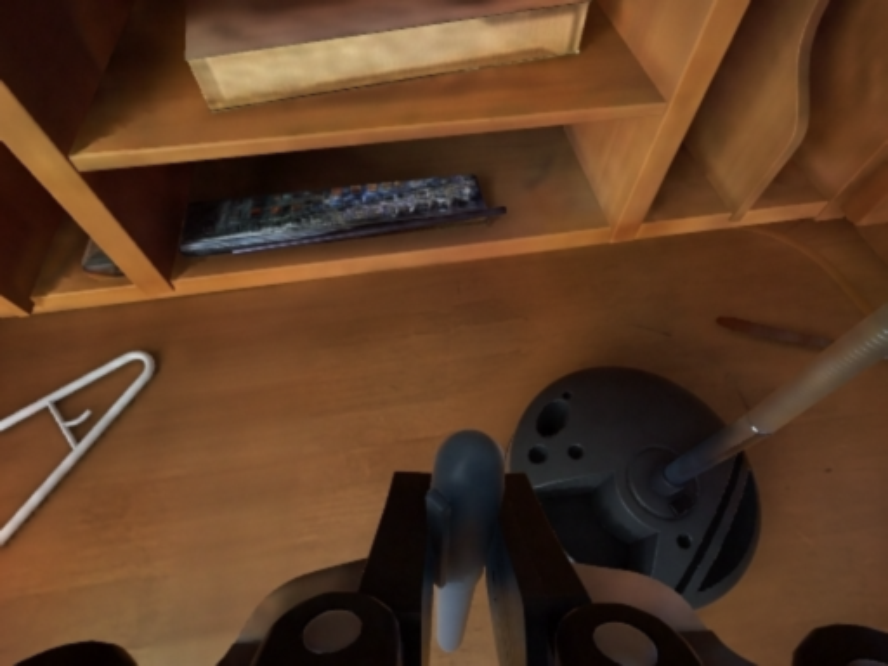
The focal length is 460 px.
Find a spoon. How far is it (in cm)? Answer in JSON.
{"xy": [786, 335], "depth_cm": 42.0}
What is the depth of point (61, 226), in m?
0.286
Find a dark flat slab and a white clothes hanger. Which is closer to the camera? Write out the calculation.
Dark flat slab: pixel (198, 236), depth ≈ 26.4 cm
White clothes hanger: pixel (52, 483), depth ≈ 35.7 cm
Depths: 26.4 < 35.7
Closer to the camera: dark flat slab
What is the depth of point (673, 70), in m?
0.202
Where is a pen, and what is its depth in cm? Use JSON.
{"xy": [455, 533], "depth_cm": 6.3}
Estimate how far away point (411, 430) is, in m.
0.383
